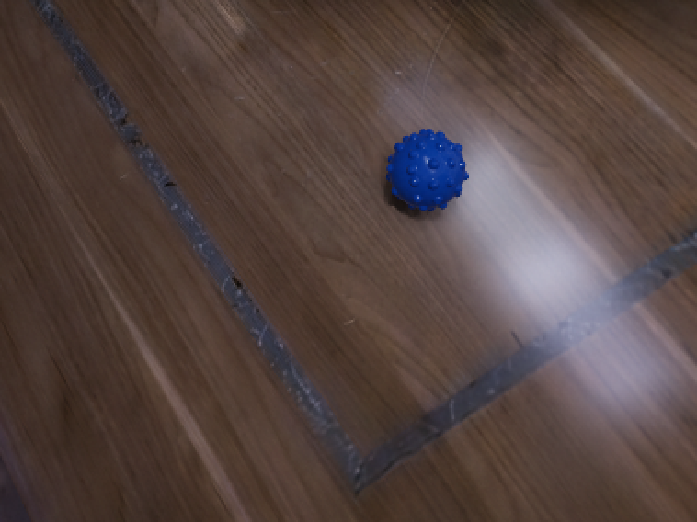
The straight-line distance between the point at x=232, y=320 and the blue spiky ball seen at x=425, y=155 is 21.3 cm.
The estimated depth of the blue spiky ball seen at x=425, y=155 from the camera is 38.4 cm.
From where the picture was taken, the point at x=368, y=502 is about 42.3 cm away.
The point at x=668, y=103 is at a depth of 41.4 cm.
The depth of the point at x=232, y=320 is 45.5 cm.
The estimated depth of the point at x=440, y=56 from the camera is 44.7 cm.
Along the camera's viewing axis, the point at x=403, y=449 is 42.3 cm out.
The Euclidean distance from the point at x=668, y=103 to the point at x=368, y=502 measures 38.1 cm.
